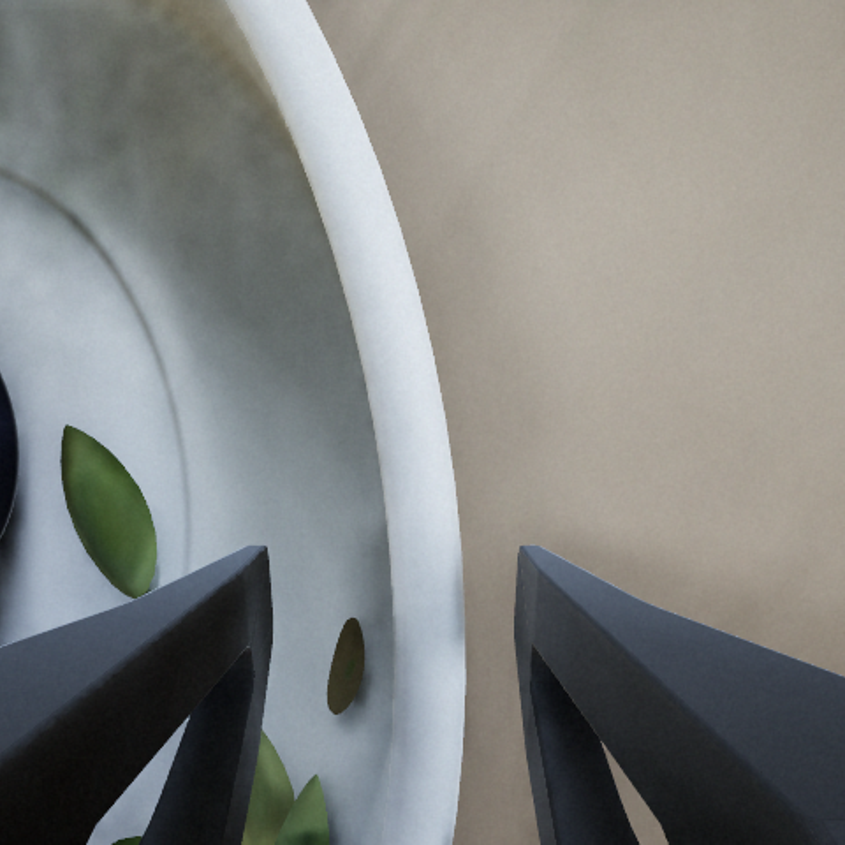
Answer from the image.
| fingertip-to-small dark leaf @ <352, 657> distance | 0.033 m |
| the fallen leaf @ <106, 516> from gripper fingertips | 0.078 m |
| EE vertical move in image to aim at the spot at <361, 4> | Up |
| fingertip-to-spot at <733, 146> displacement | Right by 0.048 m, then up by 0.054 m, then forward by 0.028 m |
| the spot at <361, 4> forward separation from the fingertips along the gripper's pointing direction | 0.064 m |
| the spot at <361, 4> horizontal offset from tool tip | Left by 0.006 m |
